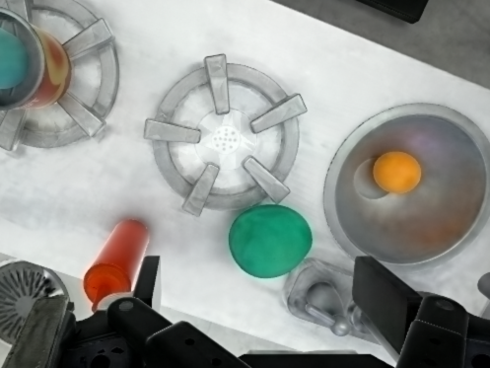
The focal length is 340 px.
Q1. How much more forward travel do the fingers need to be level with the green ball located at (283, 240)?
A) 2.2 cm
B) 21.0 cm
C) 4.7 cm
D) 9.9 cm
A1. D

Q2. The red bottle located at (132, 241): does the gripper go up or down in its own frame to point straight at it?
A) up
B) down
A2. B

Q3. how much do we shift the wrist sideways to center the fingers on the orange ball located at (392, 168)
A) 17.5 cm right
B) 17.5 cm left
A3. A

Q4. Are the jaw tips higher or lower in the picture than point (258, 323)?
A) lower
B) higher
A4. B

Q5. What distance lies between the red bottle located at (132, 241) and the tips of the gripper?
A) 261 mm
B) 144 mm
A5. B

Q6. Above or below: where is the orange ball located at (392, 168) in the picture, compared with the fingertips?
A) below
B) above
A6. B

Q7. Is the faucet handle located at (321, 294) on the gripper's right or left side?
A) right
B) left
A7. A

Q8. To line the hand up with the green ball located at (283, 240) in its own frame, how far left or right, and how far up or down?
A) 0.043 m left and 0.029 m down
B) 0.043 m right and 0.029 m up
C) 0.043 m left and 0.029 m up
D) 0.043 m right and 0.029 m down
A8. D

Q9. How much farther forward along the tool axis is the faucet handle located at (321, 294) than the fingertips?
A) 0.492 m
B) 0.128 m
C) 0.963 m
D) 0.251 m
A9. B

